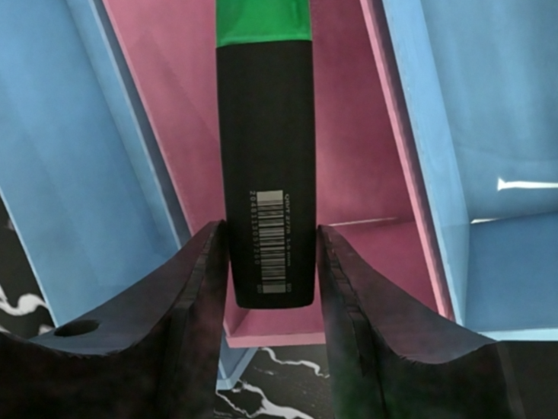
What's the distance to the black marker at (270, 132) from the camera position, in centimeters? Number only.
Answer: 14.0
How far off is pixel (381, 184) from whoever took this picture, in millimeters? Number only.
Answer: 216
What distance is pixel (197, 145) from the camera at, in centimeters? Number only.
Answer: 17.8
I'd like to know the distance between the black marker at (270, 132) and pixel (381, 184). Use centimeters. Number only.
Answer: 8.9
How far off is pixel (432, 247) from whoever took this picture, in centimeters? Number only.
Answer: 14.8
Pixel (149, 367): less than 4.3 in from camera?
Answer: Yes.
